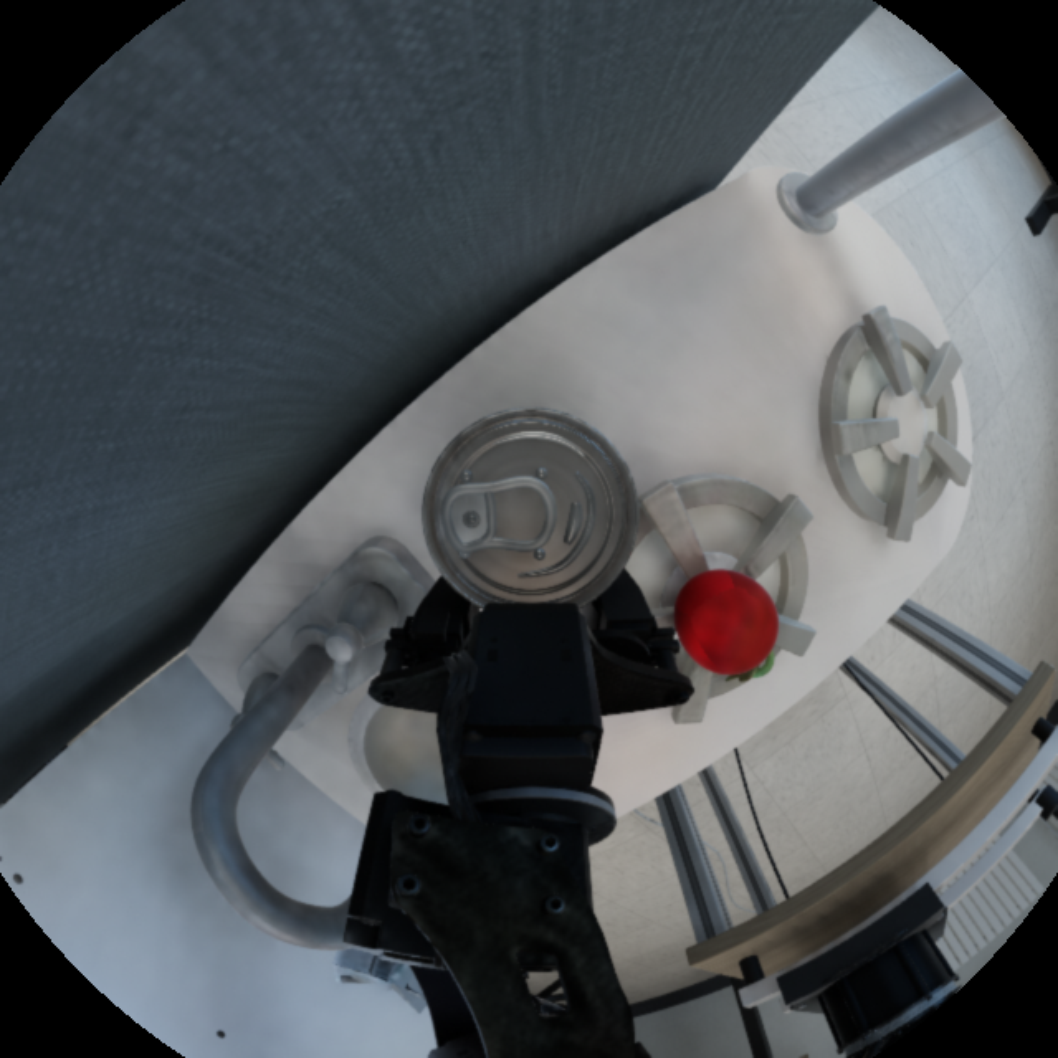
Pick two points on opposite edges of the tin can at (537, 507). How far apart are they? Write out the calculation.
Actual size ≈ 6.9 cm
Edges: (421, 507), (637, 507)
Size in the image = 637 - 421 = 216 px
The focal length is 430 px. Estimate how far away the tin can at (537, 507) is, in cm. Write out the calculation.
Distance from the camera = focal length * actual size / size in the image = 430 * 6.9 / 216 = 13.7 cm
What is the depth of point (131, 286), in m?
0.042
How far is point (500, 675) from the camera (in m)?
0.088
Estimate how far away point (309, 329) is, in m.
0.105
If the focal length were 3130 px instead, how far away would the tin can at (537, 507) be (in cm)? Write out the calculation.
Distance from the camera = focal length * actual size / size in the image = 3130 * 6.9 / 216 = 100.0 cm
